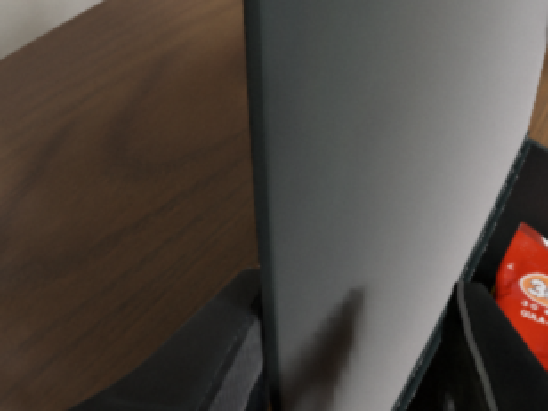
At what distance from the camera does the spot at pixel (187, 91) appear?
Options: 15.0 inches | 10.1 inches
15.0 inches
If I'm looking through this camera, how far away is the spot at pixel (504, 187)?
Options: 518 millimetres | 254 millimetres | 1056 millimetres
254 millimetres
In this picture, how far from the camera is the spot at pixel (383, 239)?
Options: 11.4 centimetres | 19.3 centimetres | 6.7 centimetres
11.4 centimetres
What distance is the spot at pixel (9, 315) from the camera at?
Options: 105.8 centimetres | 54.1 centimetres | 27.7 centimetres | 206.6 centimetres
27.7 centimetres
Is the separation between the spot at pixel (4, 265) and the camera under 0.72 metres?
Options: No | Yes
Yes
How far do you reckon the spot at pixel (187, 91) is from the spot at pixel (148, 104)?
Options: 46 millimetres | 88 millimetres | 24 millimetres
24 millimetres
